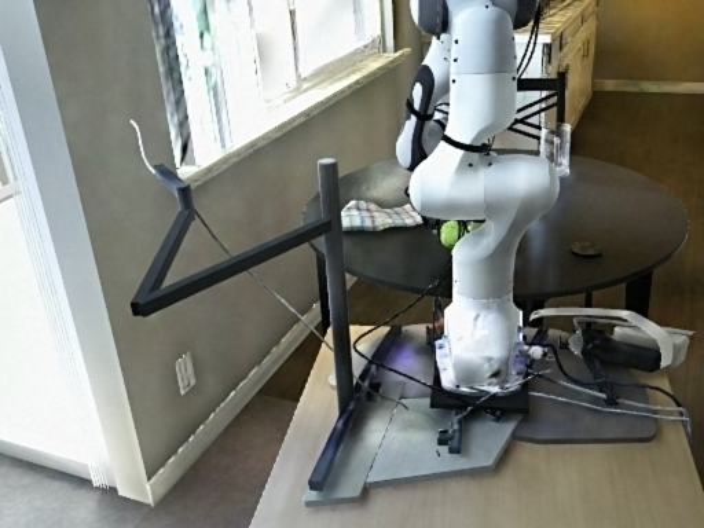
Camera distance of the black lid at column 594, row 248? In feet, please. Roughly is fine. Leave out the unit.
6
Estimate depth: the white checkered cloth at column 349, row 215. In feet, please. Roughly is fine. Leave out the unit.
7
Would you say the spot at pixel column 255, row 238 is behind the spot at pixel column 178, row 341, depth-wise, from the camera's view? (yes/no)
Yes
Say the depth of the spot at pixel column 538, row 277. In feet, please. Roughly is fine. Leave out the unit.
6
How far does the spot at pixel column 523, row 473 lie from the point of view of this shot? In feet, please. Roughly is fine. Leave out the unit.
4
